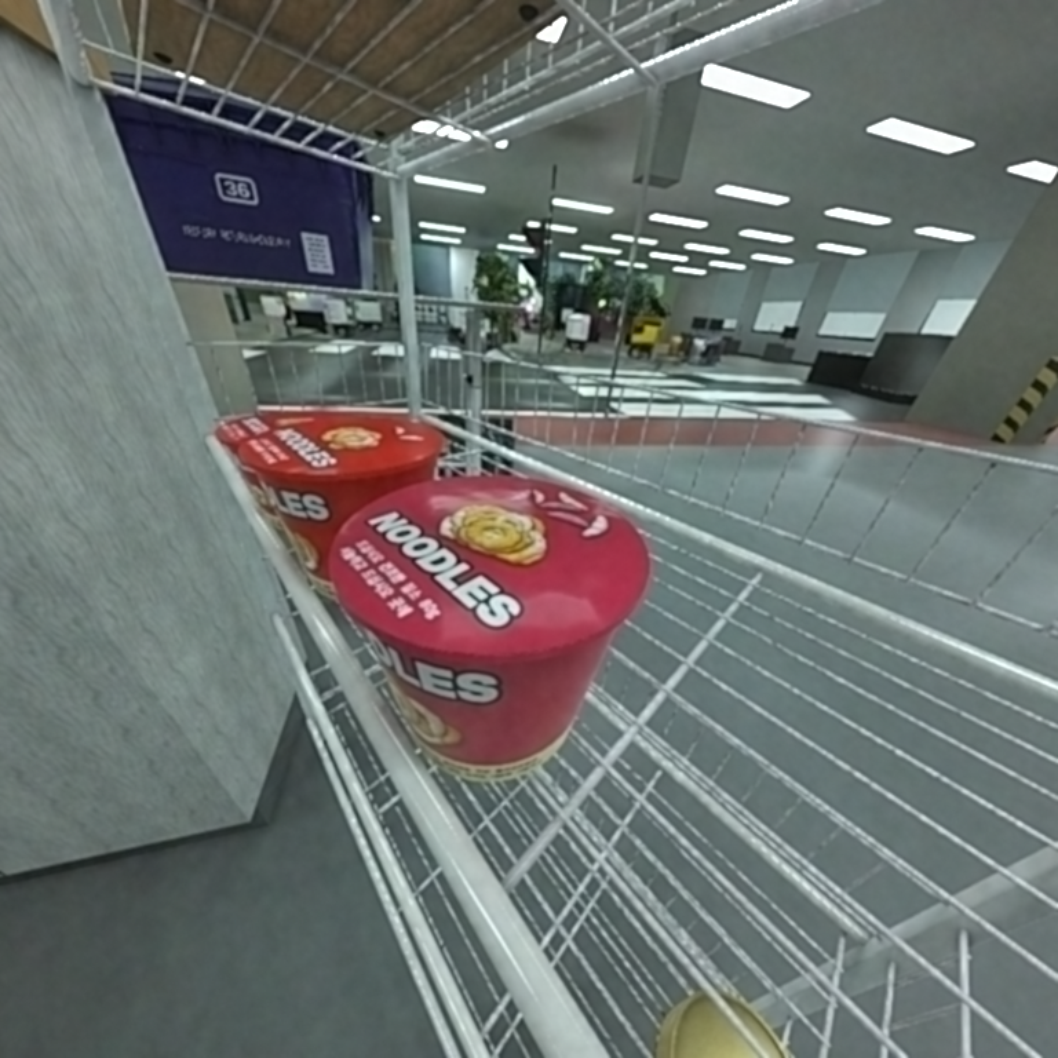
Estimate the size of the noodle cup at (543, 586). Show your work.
Real size ~ 8.6 cm
Opposite edges: (384, 672), (640, 535)
Apparent size = sqrt((640 - 384)**2 + (672 - 535)**2) = 290 px
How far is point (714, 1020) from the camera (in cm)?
21.8
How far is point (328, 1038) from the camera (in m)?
0.41
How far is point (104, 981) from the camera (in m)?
0.43
